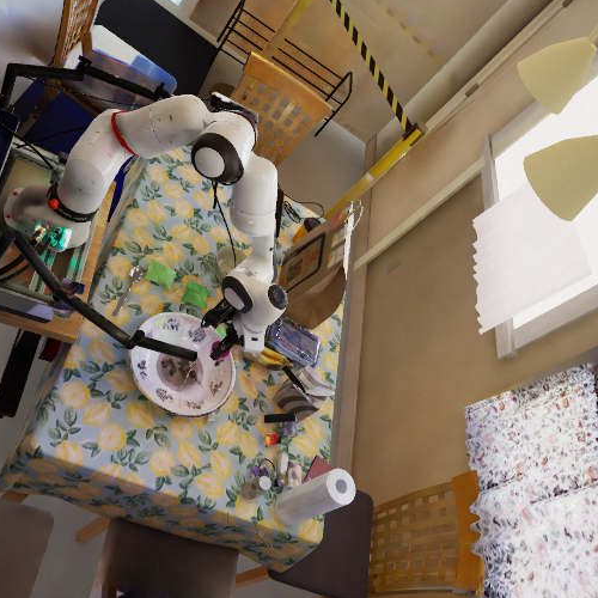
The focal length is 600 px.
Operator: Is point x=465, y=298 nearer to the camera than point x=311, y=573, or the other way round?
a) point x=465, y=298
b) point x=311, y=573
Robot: b)
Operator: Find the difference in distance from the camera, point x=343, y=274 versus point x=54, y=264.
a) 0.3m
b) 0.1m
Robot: a)
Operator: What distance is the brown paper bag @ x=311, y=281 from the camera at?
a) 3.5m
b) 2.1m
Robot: b)
